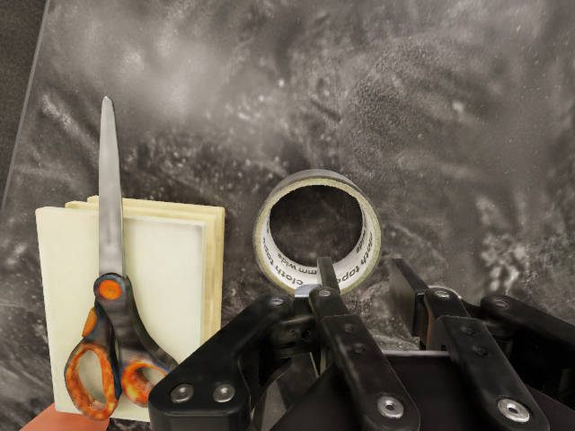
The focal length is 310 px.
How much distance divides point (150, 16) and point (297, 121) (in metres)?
0.13

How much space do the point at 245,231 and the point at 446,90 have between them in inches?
7.30

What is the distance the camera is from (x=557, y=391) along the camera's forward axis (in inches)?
3.75

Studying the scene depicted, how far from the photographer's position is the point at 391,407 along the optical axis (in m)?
0.07

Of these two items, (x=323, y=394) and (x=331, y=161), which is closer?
(x=323, y=394)

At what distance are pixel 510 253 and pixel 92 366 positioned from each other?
12.98 inches

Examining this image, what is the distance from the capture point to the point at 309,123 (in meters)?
0.24

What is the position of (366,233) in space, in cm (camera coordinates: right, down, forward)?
(5.9, 1.4, 23.7)

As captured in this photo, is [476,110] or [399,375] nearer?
[399,375]

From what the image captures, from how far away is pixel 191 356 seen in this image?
0.286 feet

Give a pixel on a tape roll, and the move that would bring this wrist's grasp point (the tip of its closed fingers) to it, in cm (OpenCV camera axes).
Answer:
[282, 275], offset (-4.2, 1.1, 5.8)

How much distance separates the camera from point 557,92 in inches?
8.85

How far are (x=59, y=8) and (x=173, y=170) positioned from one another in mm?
139

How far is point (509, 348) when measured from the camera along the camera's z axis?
0.367ft

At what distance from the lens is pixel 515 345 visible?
116 millimetres

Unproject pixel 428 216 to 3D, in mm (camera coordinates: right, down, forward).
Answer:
(112, 1, 249)

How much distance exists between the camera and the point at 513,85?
0.23 metres

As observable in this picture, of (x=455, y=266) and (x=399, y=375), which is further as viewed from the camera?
(x=455, y=266)
